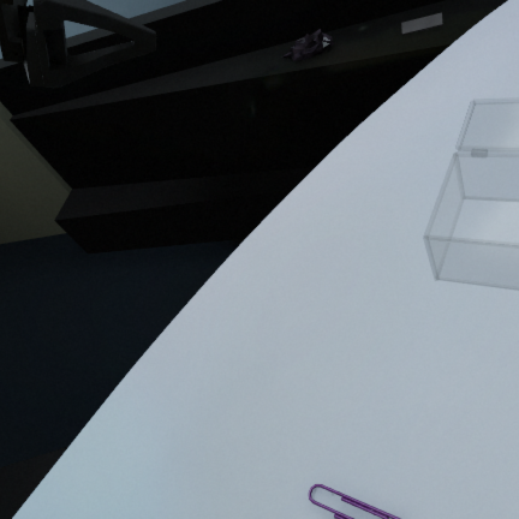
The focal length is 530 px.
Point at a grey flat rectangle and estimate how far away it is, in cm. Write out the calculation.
Pixel: (416, 28)
Edge pixels: (402, 29), (442, 19)
Apparent size = sqrt((442 - 402)**2 + (29 - 19)**2) = 41 px
Real size ~ 7.9 cm
Distance = focal length * real size / apparent size = 530 * 7.9 / 41 = 102.1 cm
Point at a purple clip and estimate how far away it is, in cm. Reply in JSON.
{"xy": [357, 503], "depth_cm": 21.5}
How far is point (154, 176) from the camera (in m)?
1.531
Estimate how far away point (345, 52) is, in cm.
111.6
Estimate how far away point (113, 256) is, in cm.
165.9
